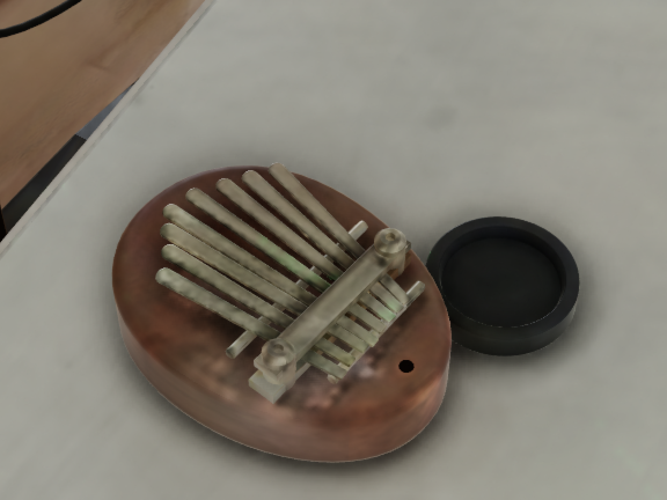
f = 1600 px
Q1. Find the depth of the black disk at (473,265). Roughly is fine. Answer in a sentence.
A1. That's 13 inches.

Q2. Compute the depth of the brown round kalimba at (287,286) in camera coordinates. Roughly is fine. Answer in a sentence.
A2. It's about 12 inches away.

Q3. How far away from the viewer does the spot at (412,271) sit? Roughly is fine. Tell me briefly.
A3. 12 inches or so.

